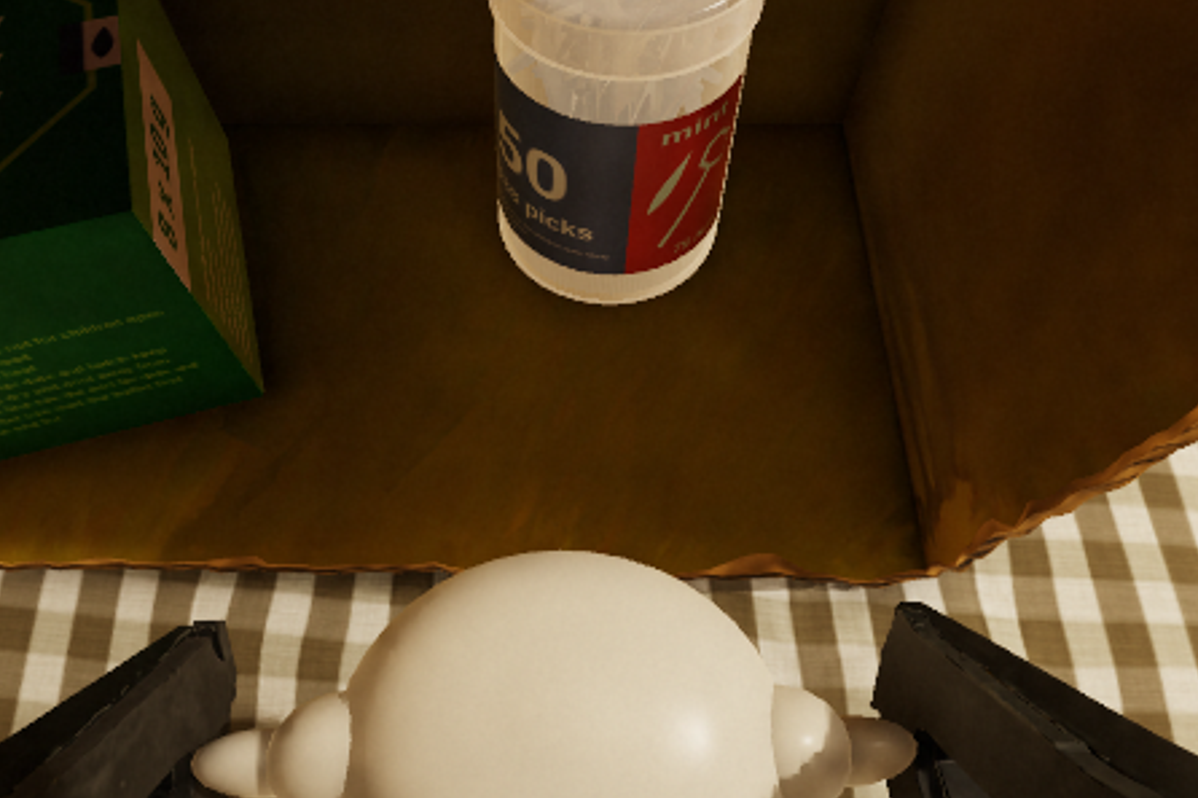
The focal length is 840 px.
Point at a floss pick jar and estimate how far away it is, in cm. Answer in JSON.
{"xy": [581, 47], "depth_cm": 16.2}
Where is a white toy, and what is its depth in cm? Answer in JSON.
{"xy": [635, 710], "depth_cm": 7.4}
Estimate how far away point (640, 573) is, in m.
0.09
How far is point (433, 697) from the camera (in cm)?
7.5
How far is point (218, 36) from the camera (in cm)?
23.9
